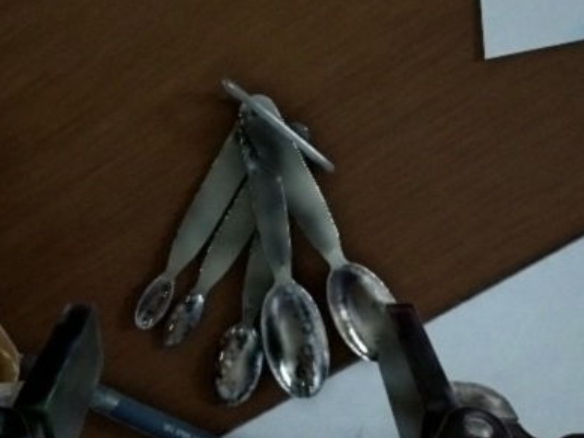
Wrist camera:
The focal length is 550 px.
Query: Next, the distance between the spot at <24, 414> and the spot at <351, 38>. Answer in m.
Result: 0.163 m
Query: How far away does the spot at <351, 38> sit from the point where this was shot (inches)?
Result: 8.1 in
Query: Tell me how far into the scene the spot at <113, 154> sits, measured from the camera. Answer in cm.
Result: 20.7 cm
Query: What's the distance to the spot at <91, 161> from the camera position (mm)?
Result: 207 mm
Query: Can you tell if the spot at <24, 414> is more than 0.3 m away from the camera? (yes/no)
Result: no
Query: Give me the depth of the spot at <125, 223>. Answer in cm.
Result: 21.6 cm
